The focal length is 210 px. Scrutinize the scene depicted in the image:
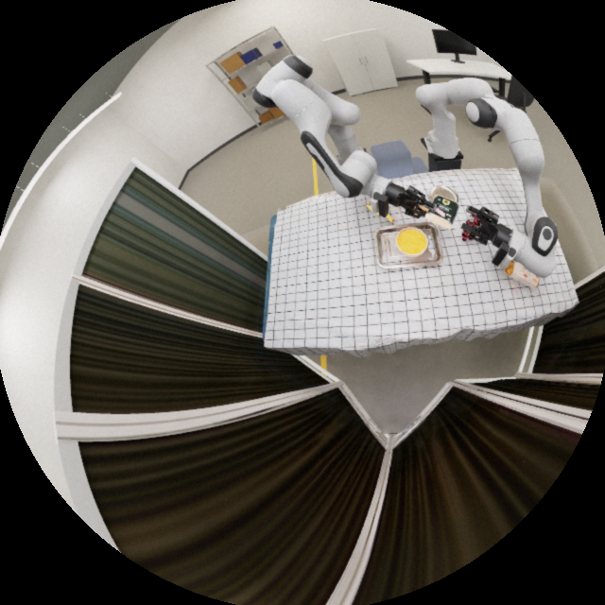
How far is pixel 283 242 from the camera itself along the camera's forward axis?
39.06 inches

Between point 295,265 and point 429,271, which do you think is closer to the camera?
point 429,271

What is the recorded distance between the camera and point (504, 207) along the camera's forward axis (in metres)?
0.550

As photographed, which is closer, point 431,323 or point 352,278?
point 431,323

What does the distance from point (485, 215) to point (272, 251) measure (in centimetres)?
88.8

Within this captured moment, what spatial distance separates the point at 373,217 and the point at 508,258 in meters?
0.561

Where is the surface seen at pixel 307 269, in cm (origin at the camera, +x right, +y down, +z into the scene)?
(2.2, -13.6, 88.5)

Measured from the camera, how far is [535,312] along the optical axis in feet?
1.399

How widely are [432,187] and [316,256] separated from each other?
0.617m

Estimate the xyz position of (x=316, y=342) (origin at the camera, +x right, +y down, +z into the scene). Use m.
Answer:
(0.051, 0.149, 0.778)

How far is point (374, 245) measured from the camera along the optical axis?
782 millimetres

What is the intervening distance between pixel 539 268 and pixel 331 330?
743mm

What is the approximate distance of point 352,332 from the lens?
726 millimetres

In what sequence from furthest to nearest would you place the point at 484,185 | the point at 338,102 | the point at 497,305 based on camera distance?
the point at 484,185 → the point at 338,102 → the point at 497,305

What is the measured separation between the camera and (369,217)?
0.827 metres

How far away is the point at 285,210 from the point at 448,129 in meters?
0.932

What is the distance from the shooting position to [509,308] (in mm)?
484

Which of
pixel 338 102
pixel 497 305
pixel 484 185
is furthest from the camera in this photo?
pixel 484 185

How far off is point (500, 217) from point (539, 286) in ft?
1.051

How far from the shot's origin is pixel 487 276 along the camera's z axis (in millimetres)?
552

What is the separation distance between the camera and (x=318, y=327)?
79.2 cm

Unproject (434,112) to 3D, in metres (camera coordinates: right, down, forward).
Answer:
(0.557, -0.801, 0.518)

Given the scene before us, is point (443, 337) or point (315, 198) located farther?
point (315, 198)
